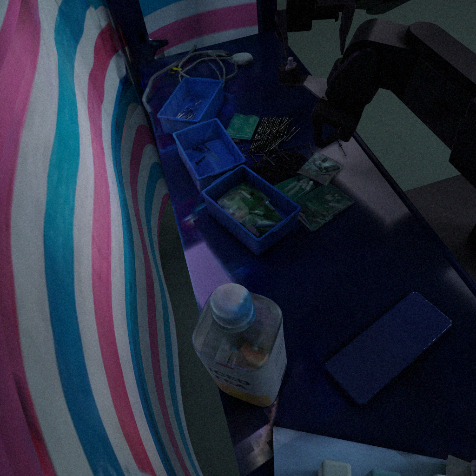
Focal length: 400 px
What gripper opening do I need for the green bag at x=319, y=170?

5.8 centimetres

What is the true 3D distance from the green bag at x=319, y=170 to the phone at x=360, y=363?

34.5 centimetres

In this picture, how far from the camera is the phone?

50.1 centimetres

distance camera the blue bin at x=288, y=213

65.6 centimetres

